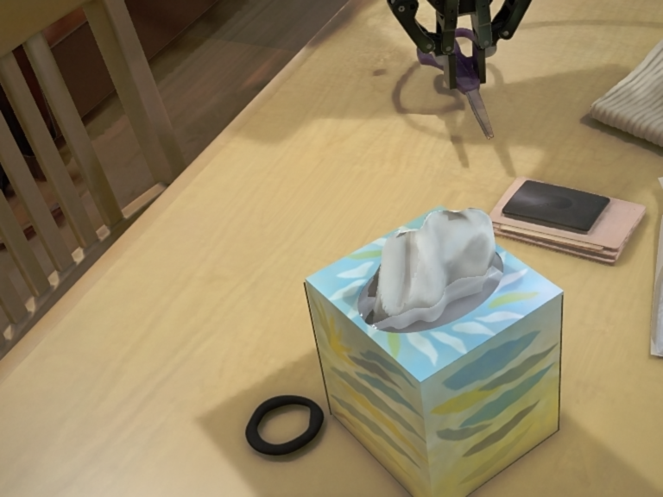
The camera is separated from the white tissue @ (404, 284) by 58.1 centimeters.
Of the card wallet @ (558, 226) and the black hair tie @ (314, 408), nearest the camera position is the black hair tie.
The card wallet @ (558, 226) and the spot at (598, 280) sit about 6.2 centimeters from each other.
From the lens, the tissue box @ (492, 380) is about 58.7 centimeters away.
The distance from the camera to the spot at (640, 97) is 92.8 centimeters.
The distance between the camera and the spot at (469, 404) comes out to 58.5 centimeters.
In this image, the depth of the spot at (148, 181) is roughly 229.9 centimeters.
